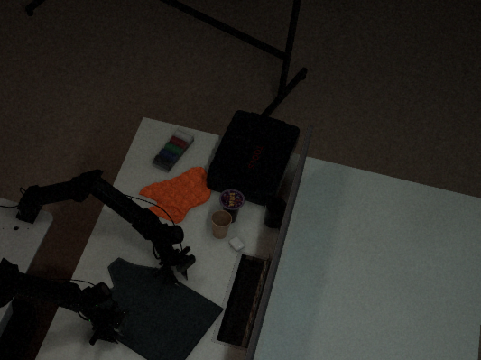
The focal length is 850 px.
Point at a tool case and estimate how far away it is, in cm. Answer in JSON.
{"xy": [245, 162], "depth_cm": 321.5}
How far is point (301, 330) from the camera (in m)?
2.879
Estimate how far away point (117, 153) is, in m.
4.324
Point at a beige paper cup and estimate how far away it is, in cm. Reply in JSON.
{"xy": [217, 222], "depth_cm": 311.0}
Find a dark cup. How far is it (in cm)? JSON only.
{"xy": [227, 198], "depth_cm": 307.5}
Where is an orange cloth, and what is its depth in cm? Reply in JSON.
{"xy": [174, 193], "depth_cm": 321.0}
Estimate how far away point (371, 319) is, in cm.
291.7
